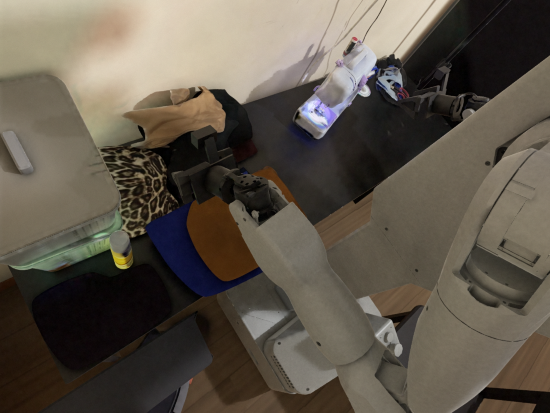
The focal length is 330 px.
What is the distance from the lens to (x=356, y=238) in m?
0.792

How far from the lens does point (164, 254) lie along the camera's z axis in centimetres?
75.7

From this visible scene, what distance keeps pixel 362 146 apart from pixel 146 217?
0.792 m

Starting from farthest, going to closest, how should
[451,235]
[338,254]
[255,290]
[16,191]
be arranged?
[255,290]
[338,254]
[451,235]
[16,191]

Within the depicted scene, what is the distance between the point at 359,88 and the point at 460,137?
677mm

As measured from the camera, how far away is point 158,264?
2.604 ft

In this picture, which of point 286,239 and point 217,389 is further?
point 217,389

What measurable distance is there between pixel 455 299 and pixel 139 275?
62.6 centimetres

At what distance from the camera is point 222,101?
3.039 feet

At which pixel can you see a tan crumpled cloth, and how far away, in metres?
[157,135], 0.803 metres

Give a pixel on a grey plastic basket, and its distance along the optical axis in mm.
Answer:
[28,254], 546 mm

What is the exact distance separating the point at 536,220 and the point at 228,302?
3.825ft

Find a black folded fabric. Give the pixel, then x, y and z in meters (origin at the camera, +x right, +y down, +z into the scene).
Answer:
[83,326], at (-0.379, 0.238, 0.648)

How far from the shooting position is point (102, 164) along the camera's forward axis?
567 mm

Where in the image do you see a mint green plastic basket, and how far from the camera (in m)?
[84,252], 0.695 m

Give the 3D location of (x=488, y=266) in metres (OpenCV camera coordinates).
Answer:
(0.253, 0.072, 0.388)

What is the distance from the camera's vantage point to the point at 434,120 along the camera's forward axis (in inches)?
55.97

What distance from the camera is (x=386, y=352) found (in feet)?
1.934

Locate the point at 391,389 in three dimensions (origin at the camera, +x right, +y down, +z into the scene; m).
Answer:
(0.193, 0.304, 0.544)

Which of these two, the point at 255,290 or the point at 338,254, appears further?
the point at 255,290

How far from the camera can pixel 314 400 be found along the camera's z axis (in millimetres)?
1493
